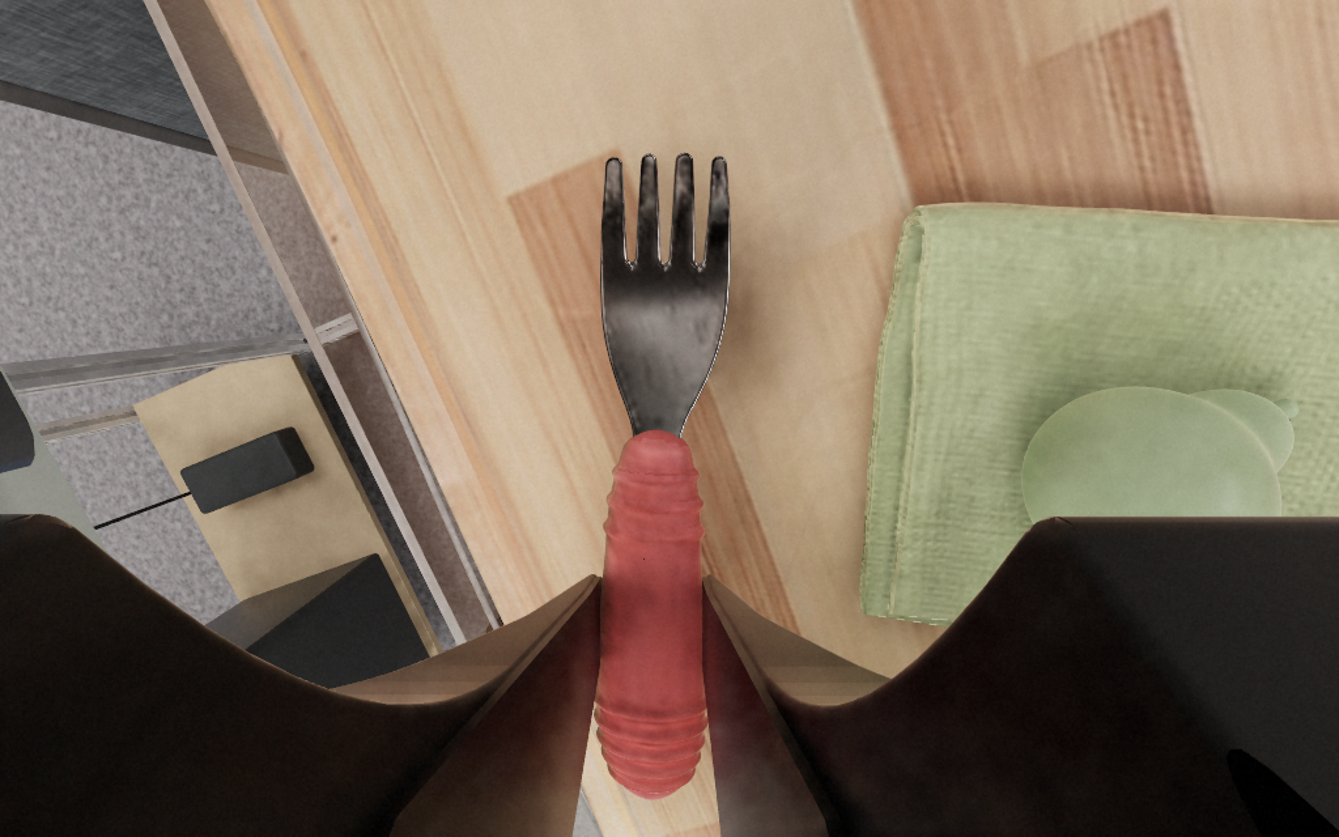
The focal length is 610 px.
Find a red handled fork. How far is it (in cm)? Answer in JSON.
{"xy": [650, 597], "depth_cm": 11.6}
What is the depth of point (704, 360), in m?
0.12
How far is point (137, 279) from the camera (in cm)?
80.1
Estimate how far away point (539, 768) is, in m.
0.07
